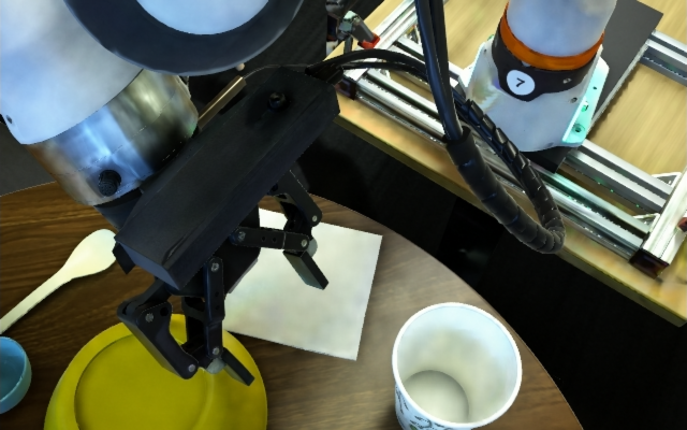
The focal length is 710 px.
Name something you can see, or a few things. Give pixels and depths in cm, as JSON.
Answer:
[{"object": "beige spoon", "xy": [82, 259], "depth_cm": 62.5}, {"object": "paper cup", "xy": [467, 369], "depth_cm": 55.8}]

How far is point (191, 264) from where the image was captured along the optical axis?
0.332m

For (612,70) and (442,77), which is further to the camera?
(612,70)

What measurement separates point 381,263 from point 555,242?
30.6cm

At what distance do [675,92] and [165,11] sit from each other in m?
0.980

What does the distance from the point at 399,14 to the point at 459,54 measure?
0.109m

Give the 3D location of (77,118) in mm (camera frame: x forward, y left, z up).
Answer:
(347, 130, 47)

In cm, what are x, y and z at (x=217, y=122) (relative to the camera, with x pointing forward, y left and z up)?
(38.2, 6.8, 5.0)

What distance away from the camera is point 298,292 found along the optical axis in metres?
0.619

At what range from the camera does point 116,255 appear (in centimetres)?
33.4

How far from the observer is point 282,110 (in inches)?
14.34

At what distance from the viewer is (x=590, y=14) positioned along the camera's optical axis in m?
0.735

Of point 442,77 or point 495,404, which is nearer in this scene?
point 442,77

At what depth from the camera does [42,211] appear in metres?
0.652

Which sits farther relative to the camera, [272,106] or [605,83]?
[605,83]

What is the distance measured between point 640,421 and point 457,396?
1.266 metres

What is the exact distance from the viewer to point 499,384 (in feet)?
1.672

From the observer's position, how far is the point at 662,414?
5.430 feet
